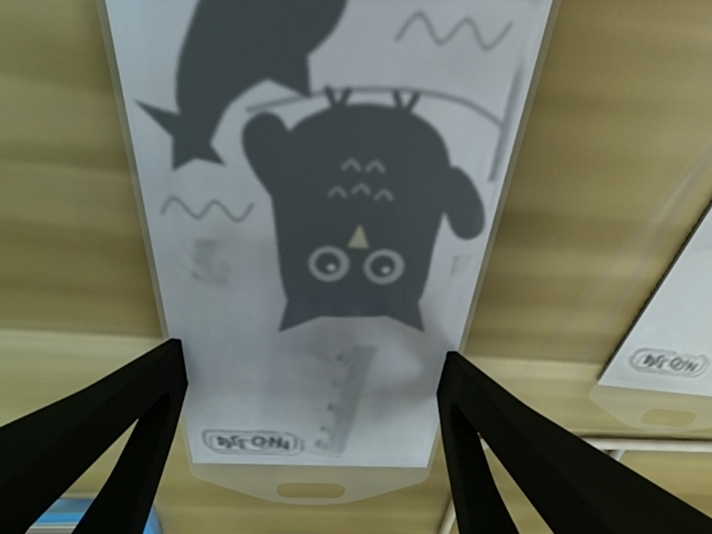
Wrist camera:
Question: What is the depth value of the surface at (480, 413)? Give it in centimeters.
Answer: 8.8 centimeters

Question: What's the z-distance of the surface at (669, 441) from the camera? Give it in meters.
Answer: 0.178 meters

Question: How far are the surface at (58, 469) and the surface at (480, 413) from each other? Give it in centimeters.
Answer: 7.7 centimeters

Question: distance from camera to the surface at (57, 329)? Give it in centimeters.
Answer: 13.7 centimeters

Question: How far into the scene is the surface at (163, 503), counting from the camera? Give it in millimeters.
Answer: 189 millimeters

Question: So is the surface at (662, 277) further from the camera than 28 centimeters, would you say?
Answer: no

